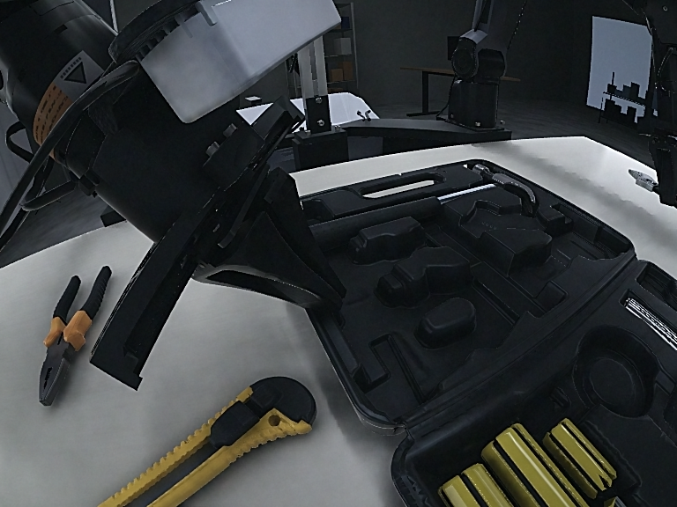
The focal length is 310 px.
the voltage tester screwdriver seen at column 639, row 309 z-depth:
5 in
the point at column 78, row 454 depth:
4 in
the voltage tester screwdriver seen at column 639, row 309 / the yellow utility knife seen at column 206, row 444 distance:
11 in
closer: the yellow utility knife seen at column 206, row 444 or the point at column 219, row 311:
The yellow utility knife seen at column 206, row 444
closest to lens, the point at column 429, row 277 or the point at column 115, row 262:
The point at column 429, row 277
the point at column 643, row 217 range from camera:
10 in
